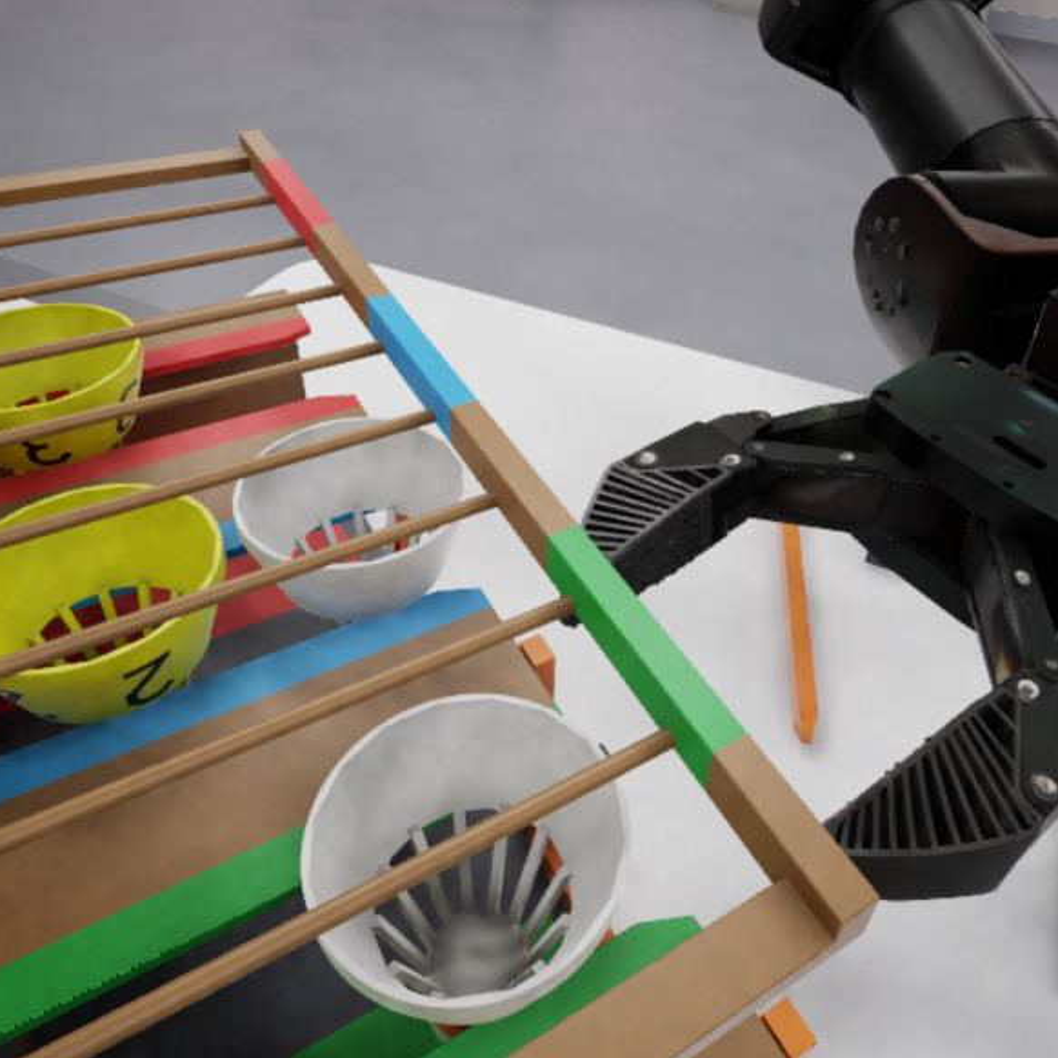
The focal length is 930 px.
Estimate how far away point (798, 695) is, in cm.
37.3
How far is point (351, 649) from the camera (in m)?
0.260
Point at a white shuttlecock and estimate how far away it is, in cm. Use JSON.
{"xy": [491, 951], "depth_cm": 22.6}
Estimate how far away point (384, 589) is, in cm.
25.7
